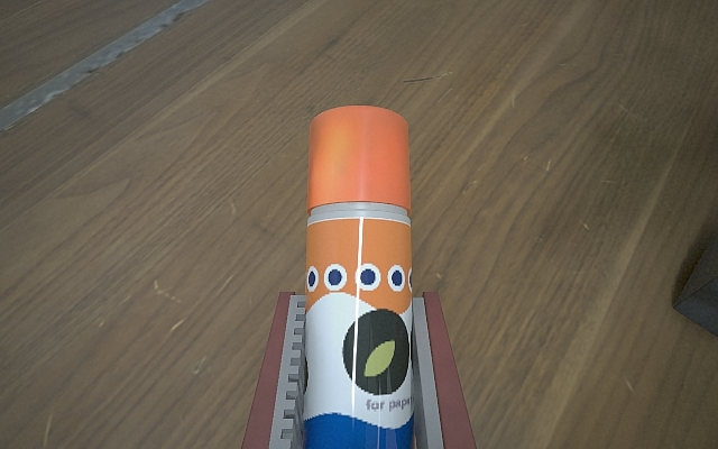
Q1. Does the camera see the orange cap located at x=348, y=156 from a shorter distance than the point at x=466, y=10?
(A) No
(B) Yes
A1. B

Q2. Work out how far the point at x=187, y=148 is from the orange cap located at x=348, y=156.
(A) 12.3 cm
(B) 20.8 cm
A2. B

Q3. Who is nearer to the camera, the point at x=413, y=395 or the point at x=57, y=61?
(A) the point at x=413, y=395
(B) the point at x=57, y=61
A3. A

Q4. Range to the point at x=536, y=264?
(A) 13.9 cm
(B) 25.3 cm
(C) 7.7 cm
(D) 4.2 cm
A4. B

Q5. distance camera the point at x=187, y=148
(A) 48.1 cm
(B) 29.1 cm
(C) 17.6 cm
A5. B

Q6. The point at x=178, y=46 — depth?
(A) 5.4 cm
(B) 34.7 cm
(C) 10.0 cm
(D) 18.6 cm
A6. B

